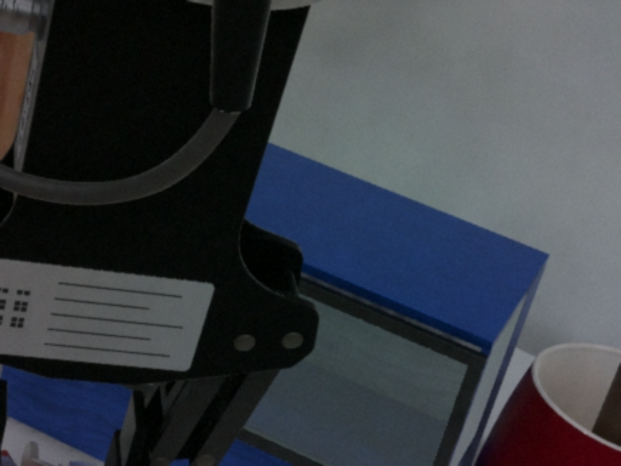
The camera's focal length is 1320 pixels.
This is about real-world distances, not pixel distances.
Euclidean distance point (x=574, y=227) to point (x=499, y=262): 18.6 cm
Euclidean distance point (x=355, y=169) to point (x=433, y=319): 28.2 cm
Euclidean distance point (x=164, y=313) to point (x=393, y=78): 44.3 cm
sensor-to-point (x=433, y=319) distance: 44.6 cm
camera proximity point (x=499, y=262) vs point (x=574, y=227): point (x=499, y=262)
point (x=164, y=313) depth value: 26.8 cm
depth to point (x=81, y=455): 52.1 cm
point (x=355, y=169) distance from viewpoint: 72.0 cm
